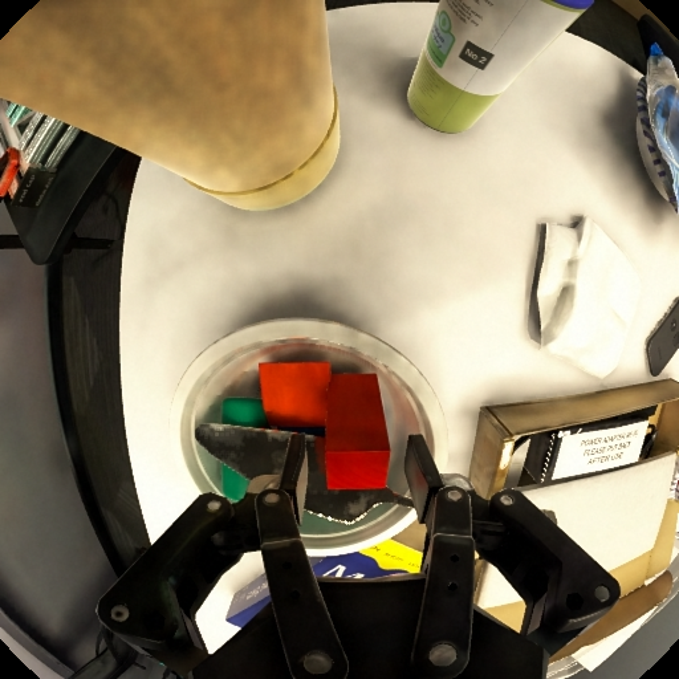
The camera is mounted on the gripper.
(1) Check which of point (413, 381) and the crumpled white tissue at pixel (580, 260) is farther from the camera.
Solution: the crumpled white tissue at pixel (580, 260)
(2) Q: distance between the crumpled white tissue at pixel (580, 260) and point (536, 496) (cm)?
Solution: 17.3 centimetres
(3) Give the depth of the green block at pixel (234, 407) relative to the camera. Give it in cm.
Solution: 16.8 centimetres
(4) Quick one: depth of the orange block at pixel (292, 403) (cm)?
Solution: 17.4 centimetres
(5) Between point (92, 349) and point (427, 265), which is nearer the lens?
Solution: point (427, 265)
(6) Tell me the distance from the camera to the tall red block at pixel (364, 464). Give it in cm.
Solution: 13.0 centimetres
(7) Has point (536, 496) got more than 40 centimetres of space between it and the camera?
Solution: no
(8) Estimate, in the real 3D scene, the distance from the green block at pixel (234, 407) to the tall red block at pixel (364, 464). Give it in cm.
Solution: 8.2 centimetres
